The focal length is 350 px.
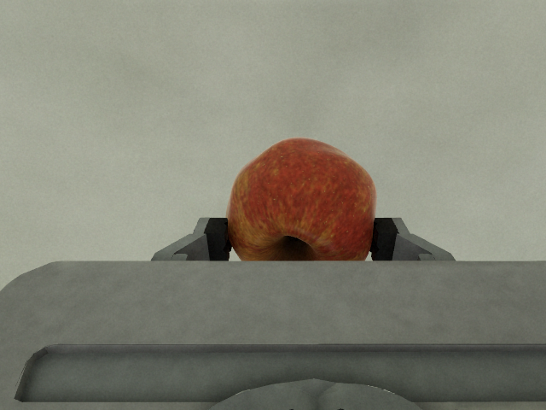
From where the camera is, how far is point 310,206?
0.142 metres

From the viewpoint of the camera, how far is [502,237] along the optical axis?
32.4cm

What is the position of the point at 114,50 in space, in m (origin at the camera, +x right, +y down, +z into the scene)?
(-0.097, -0.094, 0.218)

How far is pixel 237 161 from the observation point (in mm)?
272

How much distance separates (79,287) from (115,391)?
42 mm

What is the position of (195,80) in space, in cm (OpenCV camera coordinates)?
(-5.0, -8.1, 22.9)

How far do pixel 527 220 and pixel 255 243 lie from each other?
286 millimetres

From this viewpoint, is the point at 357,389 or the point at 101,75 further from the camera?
the point at 101,75

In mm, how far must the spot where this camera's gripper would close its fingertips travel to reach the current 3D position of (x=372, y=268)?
63

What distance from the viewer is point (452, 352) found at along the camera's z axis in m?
0.091

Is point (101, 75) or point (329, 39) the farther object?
point (101, 75)

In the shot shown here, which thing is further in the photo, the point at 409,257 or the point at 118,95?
the point at 118,95

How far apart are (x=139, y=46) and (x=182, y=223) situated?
0.155 meters

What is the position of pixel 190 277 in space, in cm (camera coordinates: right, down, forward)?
(-2.7, 2.4, 11.7)

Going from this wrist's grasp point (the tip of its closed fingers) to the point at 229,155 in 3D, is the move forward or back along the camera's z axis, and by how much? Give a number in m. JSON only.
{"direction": "forward", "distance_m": 0.092}

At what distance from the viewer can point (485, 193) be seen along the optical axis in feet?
0.942

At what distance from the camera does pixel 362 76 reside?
0.731 feet

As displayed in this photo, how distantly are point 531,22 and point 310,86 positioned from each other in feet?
0.439

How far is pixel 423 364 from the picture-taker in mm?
88

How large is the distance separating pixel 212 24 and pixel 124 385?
19.1 centimetres

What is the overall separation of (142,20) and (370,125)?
0.159 metres

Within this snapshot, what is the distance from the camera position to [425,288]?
10.9cm

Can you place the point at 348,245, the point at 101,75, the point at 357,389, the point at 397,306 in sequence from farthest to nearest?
1. the point at 101,75
2. the point at 348,245
3. the point at 397,306
4. the point at 357,389

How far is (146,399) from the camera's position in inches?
3.28

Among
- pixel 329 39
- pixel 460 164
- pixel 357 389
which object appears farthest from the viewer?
pixel 460 164

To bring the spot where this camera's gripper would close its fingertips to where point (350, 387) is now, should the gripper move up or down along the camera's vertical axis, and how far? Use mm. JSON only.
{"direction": "down", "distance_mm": 24}

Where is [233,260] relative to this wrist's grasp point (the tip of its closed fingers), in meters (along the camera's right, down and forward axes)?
(-0.054, 0.044, 0.180)
